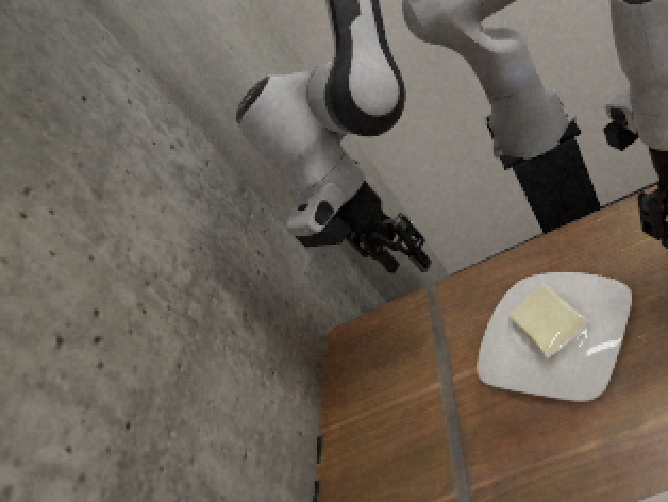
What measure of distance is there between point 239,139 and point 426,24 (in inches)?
16.25

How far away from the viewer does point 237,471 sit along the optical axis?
0.731 metres

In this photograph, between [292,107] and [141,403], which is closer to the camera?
[141,403]

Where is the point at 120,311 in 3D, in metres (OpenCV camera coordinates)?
(-0.226, 0.068, 0.692)

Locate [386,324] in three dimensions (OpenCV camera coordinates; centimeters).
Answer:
(9.9, 13.0, 98.6)

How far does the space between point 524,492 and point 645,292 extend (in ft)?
1.054

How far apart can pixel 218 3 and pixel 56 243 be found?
83.7cm

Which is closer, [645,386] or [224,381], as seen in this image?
[645,386]

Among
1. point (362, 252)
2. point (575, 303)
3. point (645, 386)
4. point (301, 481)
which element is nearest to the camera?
point (645, 386)

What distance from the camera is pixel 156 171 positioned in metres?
0.858

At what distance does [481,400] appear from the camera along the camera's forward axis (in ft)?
2.484

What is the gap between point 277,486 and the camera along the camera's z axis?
0.780m

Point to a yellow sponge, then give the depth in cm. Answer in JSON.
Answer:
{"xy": [549, 335], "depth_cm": 70.8}

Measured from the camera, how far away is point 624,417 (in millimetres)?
614

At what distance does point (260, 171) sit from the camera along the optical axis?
3.716 ft

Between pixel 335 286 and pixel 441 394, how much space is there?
441 mm

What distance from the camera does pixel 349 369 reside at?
96.3 centimetres

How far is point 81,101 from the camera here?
0.793 metres
